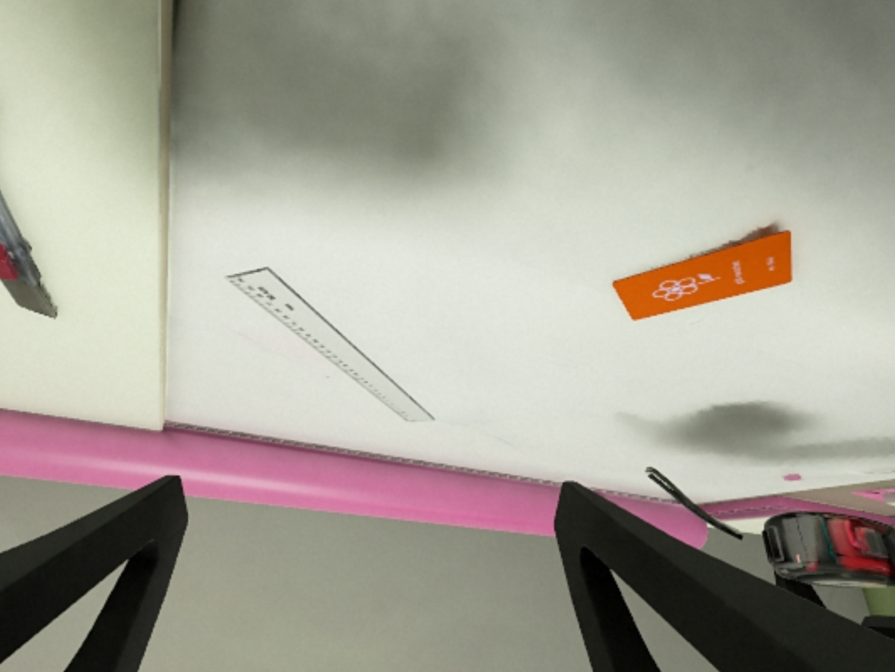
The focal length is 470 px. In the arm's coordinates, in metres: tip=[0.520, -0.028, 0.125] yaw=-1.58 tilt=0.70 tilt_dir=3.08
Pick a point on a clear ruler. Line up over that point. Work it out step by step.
Clear ruler: pixel (254, 286)
Going straight down, the gripper lands at: (401, 67)
Gap right in the picture: about -0.091 m
Gap up in the picture: about -0.149 m
Picture right, in the arm's axes = (cos(yaw), sin(yaw)) = (cos(-1.58), sin(-1.58)) = (-0.009, -1.000)
Picture up, in the arm's axes = (-sin(yaw), cos(yaw)) = (1.000, -0.009)
Move = gap right * picture right + gap up * picture up = -0.091 * (-0.009, -1.000) + (-0.149) * (1.000, -0.009) = (-0.148, 0.092) m
Target = tip + move = (0.520, -0.028) + (-0.148, 0.092) = (0.372, 0.064) m
Distance to move = sqrt((-0.148)^2 + 0.092^2) = 0.174 m
Lined up already (within 0.02 m)? 0.174 >= 0.02, so no
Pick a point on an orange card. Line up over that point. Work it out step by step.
Orange card: pixel (665, 296)
Going straight down, the gripper lands at: (401, 67)
Gap right in the picture: about 0.173 m
Gap up in the picture: about -0.133 m
Picture right, in the arm's axes = (cos(yaw), sin(yaw)) = (cos(-1.58), sin(-1.58)) = (-0.009, -1.000)
Picture up, in the arm's axes = (-sin(yaw), cos(yaw)) = (1.000, -0.009)
Move = gap right * picture right + gap up * picture up = 0.173 * (-0.009, -1.000) + (-0.133) * (1.000, -0.009) = (-0.135, -0.172) m
Target = tip + move = (0.520, -0.028) + (-0.135, -0.172) = (0.385, -0.200) m
Distance to move = sqrt((-0.135)^2 + (-0.172)^2) = 0.219 m
Lined up already (within 0.02 m)? 0.219 >= 0.02, so no
